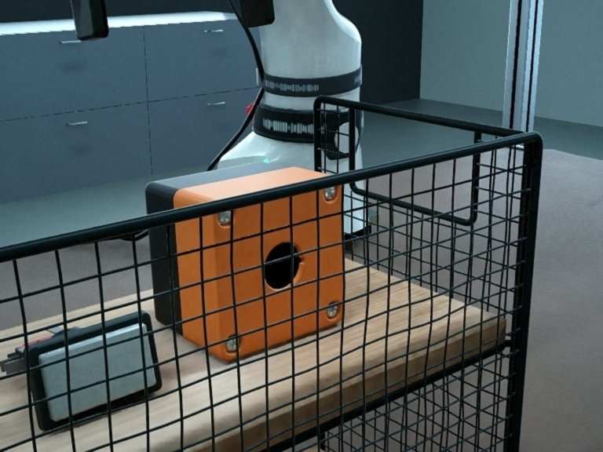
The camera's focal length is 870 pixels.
Operator: Between the spot at x=124, y=416 and the black wire shelf located at x=411, y=340, what's the distance (centimeters)? No need to be exact.
Robot: Roughly 14 cm in a straight line.
Operator: I'd like to know which is nearer the camera: the spot at x=124, y=416 or the black wire shelf located at x=411, y=340.
Robot: The spot at x=124, y=416 is the nearer one.
Operator: Can you tell how far the spot at x=599, y=341 is from the camera (centimeters)? No need to be exact.
Robot: It's 78 cm away.
Operator: How much distance lies between the spot at x=599, y=341 and the spot at x=77, y=375, point to point (centimeters)? No need to be exact.
Robot: They're about 57 cm apart.
Operator: I'd like the distance from the camera to the spot at x=514, y=60. Answer in centimeters. No need to be exact.
Robot: The spot at x=514, y=60 sits about 150 cm away.
Operator: What's the z-distance of the spot at x=543, y=428 from the camera (centimeters)? No need to be exact.
Robot: Around 64 cm.
